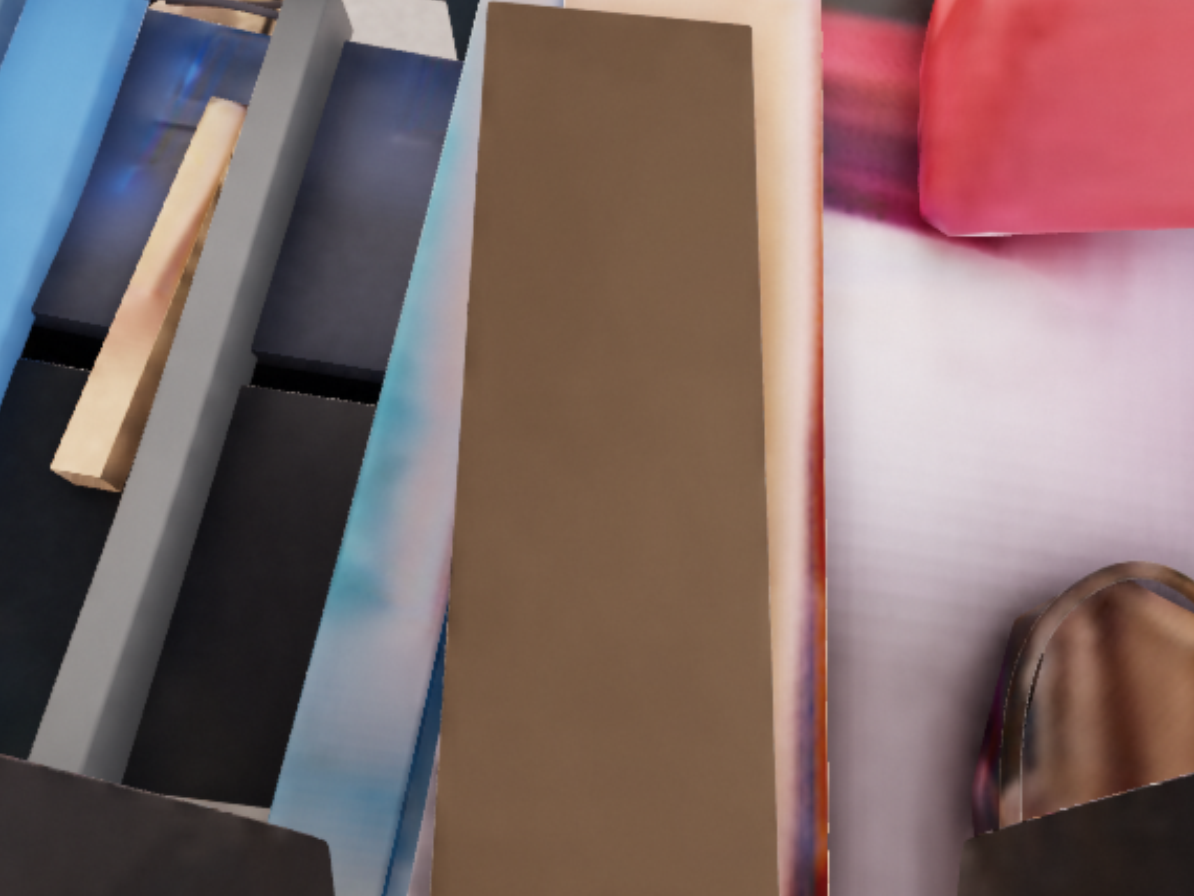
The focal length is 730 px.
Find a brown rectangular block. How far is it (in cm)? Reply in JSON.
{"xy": [593, 405], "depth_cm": 13.1}
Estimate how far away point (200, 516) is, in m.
0.394
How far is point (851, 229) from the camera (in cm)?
18.1
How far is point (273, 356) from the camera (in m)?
0.422
